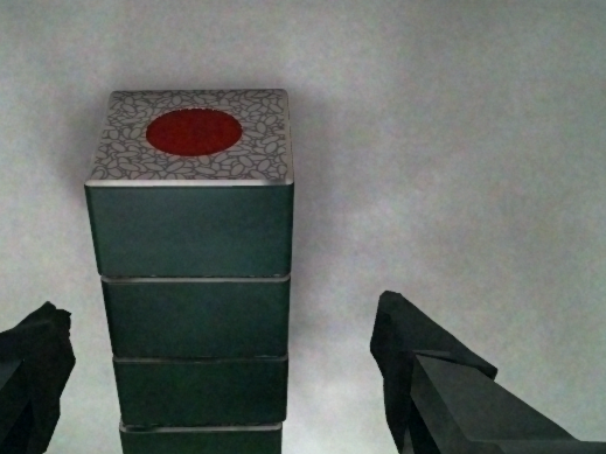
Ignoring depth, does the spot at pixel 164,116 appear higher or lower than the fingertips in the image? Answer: higher
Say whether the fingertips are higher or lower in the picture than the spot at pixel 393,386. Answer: higher
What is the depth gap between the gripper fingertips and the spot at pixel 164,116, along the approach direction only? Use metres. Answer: 0.006
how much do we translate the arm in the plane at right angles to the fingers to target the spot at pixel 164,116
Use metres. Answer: 0.012 left, then 0.045 up
